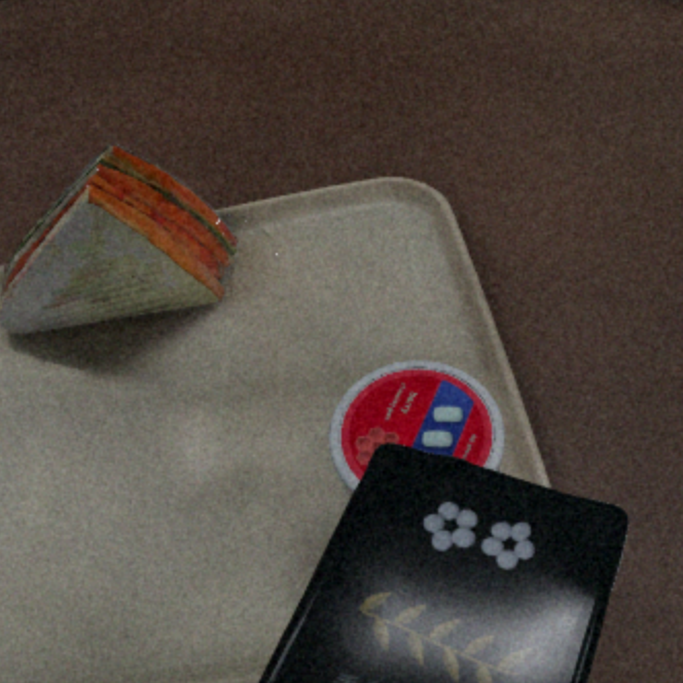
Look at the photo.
**Estimate the camera's range to the wrapped sandwich seen at (112, 258). No need to be exact.**
Approx. 30cm.

**Let me know the depth of the black pack seen at (412, 636). No need to be exact.**
Approx. 11cm.

**How much farther than the spot at (441, 626) is the spot at (225, 346) from the camera? No need to be exact.**
Approx. 23cm.

**Is the distance from the camera to the spot at (671, 556) smaller than the distance from the camera to the spot at (321, 410)? Write 1 for yes and 0 for no.**
1

**Compare the depth of the spot at (284, 338) and the spot at (301, 673). Which is farther?**
The spot at (284, 338).

**how far away is the spot at (523, 264) from the camera in this shot
No need to be exact.**
Approx. 35cm.

